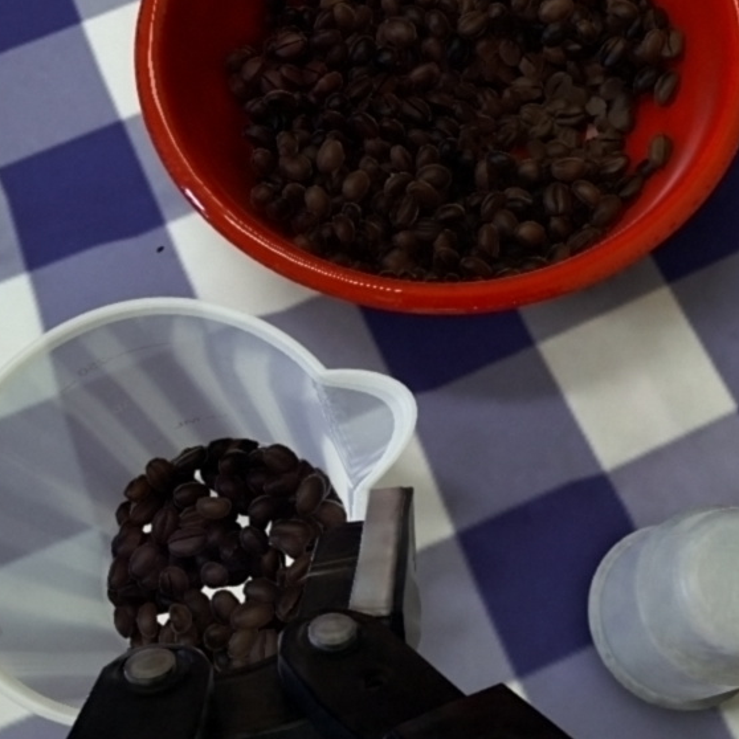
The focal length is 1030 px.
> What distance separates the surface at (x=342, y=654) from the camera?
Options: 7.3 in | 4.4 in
4.4 in
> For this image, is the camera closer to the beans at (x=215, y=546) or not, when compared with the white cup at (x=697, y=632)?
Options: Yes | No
No
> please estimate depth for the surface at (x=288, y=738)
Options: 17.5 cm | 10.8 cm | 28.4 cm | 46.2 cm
10.8 cm
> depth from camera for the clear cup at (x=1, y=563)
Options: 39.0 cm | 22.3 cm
22.3 cm
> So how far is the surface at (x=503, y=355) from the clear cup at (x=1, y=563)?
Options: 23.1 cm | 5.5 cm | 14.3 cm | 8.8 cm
14.3 cm
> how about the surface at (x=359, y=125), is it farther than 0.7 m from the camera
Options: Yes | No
No
